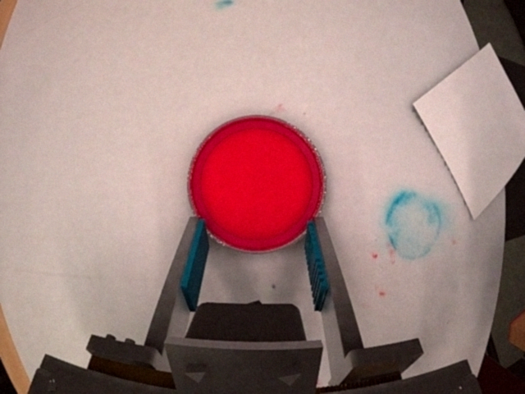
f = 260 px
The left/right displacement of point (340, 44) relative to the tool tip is 58 mm to the right.
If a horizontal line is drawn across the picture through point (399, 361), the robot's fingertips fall above it.
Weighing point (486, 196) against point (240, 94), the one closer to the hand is point (240, 94).
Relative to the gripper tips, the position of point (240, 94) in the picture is higher.
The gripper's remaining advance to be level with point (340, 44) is 78 mm.
